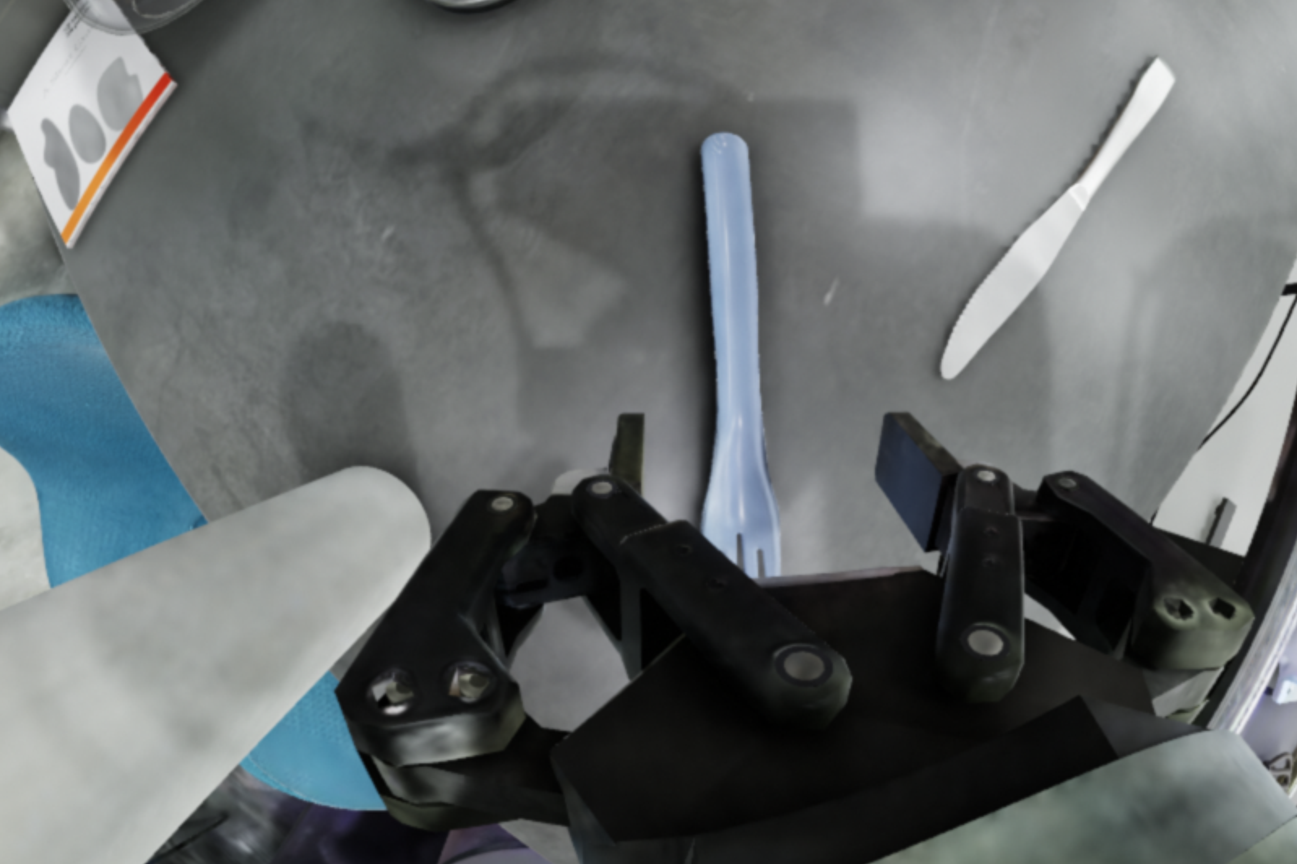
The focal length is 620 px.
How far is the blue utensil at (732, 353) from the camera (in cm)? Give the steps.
Real size ≈ 14.5 cm
Endpoints: (724, 133), (740, 535)
Apparent size = sqrt((740 - 724)^2 + (535 - 133)^2) = 402 px
Distance from the camera = focal length * real size / apparent size = 620 * 14.5 / 402 = 22.4 cm
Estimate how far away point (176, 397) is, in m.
0.21
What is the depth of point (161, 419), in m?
0.21
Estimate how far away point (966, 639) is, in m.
0.07
